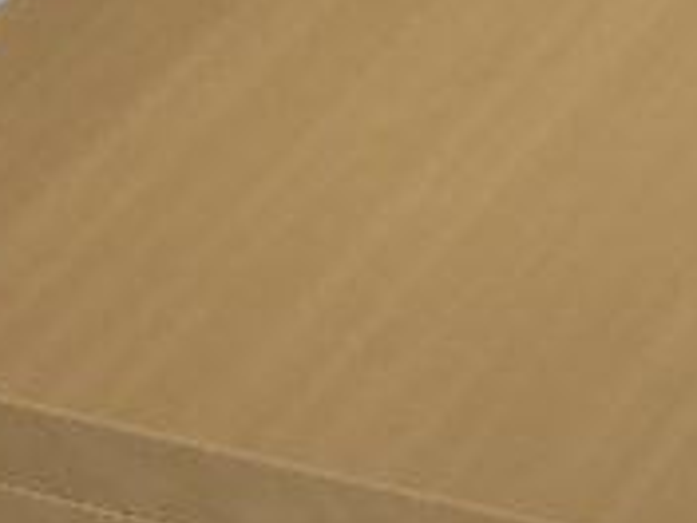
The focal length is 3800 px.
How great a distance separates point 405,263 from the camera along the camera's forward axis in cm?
67.9

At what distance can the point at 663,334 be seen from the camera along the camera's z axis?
2.137 ft

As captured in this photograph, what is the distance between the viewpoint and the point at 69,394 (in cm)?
65.8

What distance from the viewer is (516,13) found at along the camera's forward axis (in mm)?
748

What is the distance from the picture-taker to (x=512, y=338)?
65.6 centimetres

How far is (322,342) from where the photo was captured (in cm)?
66.2

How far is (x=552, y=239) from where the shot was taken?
68.0cm
